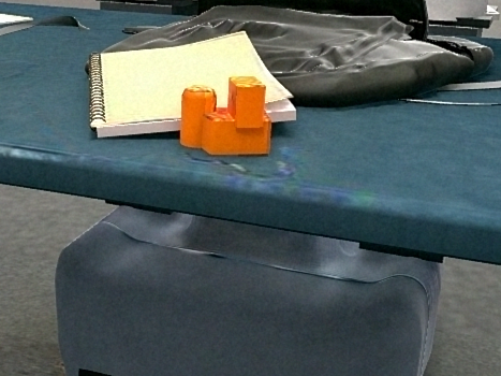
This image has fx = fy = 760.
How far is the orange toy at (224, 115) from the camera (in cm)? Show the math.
Physical span ≈ 5.9 cm
Edges: (181, 115), (267, 115)
Span in the image = 267 - 181 = 86 px
Depth = focal length · physical span / span in the image = 760 · 5.9 / 86 = 52.1 cm
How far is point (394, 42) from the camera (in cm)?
73.3
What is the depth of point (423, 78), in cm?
67.3
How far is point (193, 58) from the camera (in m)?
0.690
